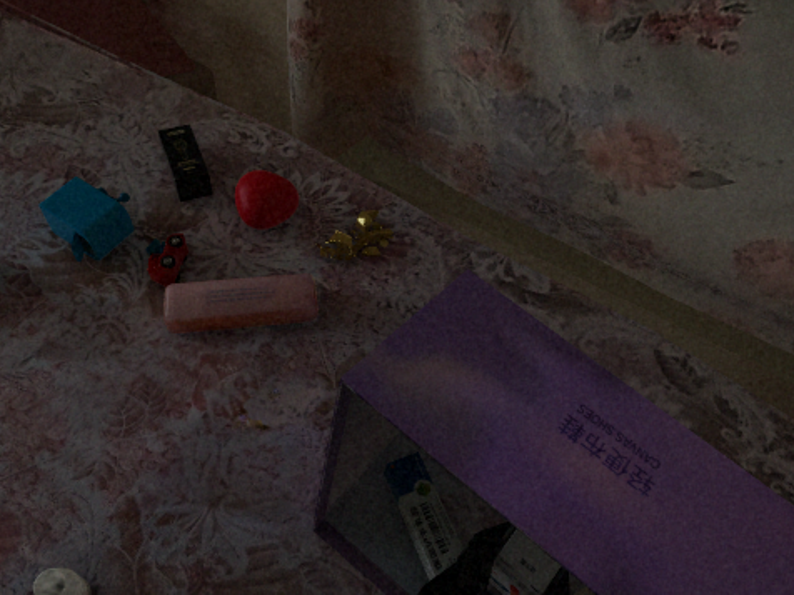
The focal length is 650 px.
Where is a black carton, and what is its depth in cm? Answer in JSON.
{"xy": [194, 185], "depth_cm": 74.4}
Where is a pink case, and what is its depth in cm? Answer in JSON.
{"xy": [287, 300], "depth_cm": 65.4}
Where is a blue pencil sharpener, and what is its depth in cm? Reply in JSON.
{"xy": [72, 217], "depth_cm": 67.0}
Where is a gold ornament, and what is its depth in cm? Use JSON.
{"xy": [369, 215], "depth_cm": 75.4}
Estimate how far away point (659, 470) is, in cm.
37.2
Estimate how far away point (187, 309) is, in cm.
64.2
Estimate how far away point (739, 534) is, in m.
0.35
